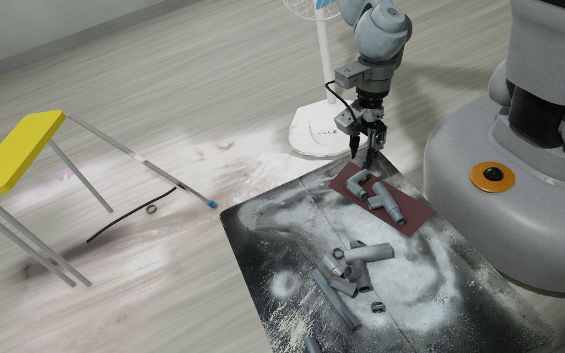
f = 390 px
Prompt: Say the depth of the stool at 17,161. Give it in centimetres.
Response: 97.3 cm

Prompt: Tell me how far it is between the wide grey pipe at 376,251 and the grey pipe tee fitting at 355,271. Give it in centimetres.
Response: 6.8 cm

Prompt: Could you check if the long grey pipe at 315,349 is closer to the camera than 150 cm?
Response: yes

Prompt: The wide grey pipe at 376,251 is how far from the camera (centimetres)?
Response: 79.9 cm

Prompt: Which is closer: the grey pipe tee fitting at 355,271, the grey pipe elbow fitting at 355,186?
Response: the grey pipe tee fitting

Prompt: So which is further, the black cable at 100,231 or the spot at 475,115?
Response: the black cable at 100,231

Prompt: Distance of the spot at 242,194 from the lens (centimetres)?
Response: 137.8 cm

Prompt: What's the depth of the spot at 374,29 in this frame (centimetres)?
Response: 68.2 cm

